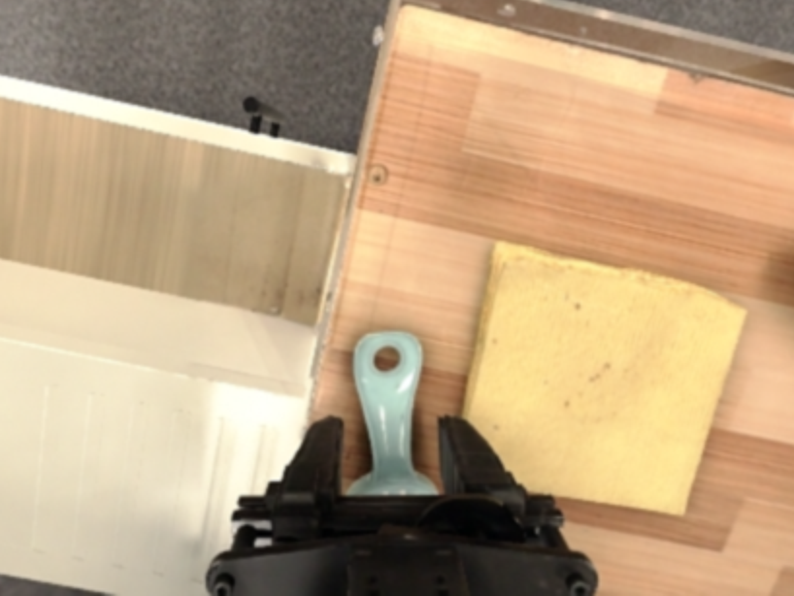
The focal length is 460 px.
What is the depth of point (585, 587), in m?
0.119
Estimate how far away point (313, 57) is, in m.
0.744
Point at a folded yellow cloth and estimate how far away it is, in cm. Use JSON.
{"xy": [612, 377], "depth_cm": 19.5}
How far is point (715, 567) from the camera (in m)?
0.221
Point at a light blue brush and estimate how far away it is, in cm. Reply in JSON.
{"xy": [391, 453], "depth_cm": 19.5}
